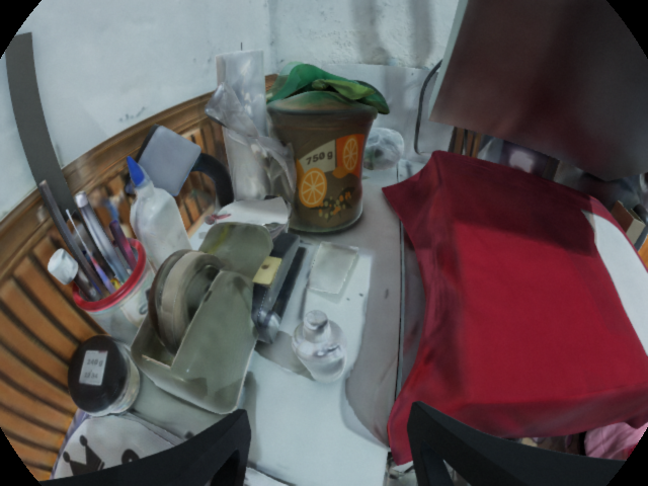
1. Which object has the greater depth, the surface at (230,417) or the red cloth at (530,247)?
red cloth at (530,247)
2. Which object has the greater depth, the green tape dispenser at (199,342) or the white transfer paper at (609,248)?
white transfer paper
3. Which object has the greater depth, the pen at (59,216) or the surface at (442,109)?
surface at (442,109)
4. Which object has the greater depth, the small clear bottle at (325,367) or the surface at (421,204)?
surface at (421,204)
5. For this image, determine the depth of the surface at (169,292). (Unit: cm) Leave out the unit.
15.4
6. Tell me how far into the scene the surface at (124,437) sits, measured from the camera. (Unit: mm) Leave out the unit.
133
